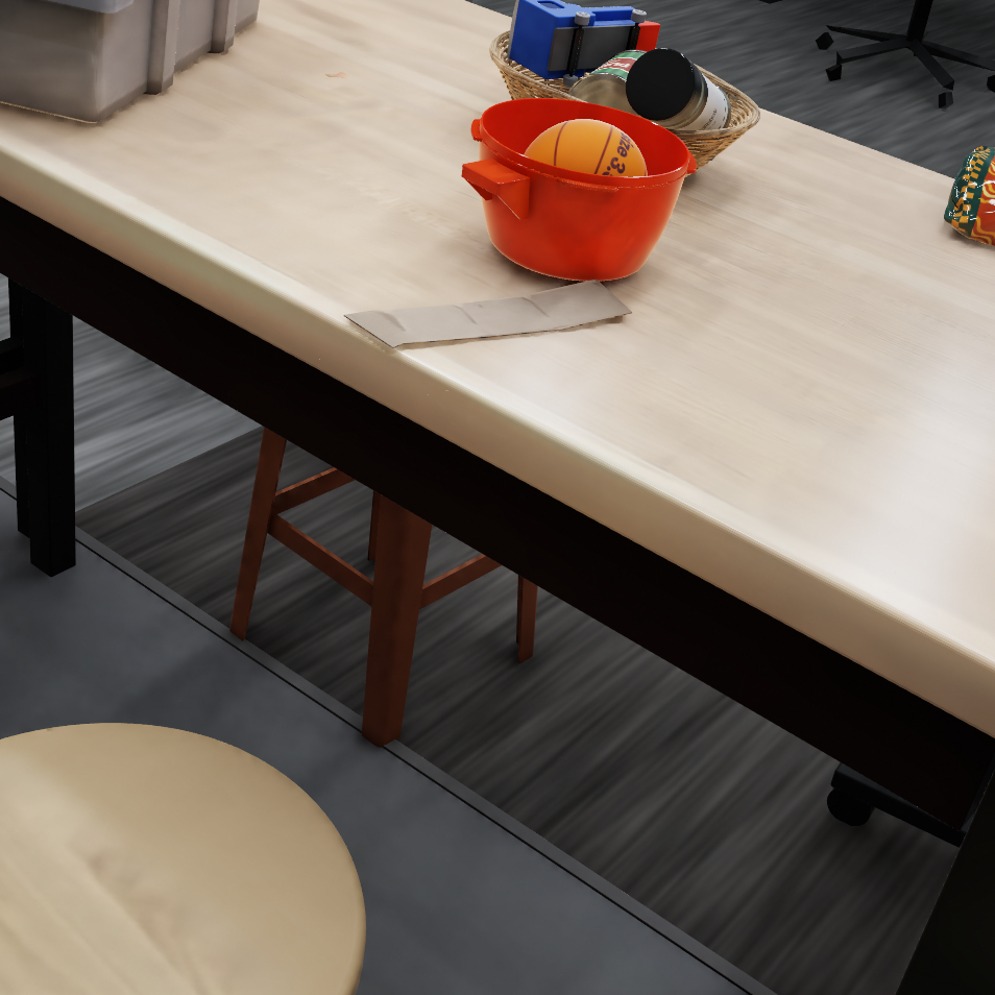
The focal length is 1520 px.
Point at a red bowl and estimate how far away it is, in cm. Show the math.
Location: (576, 237)
Endpoints: (467, 163), (671, 214)
Span in pixels = √((671 - 467)² + (214 - 163)²) = 210 px
Real span ≈ 13.5 cm
Distance from the camera = focal length × real span / span in pixels = 1520 × 13.5 / 210 = 97.7 cm
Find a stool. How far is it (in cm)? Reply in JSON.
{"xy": [402, 584], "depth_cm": 193.2}
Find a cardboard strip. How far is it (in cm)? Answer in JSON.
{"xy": [587, 294], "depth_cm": 94.8}
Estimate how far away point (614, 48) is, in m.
1.18
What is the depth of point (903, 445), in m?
0.85
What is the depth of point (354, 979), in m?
0.90
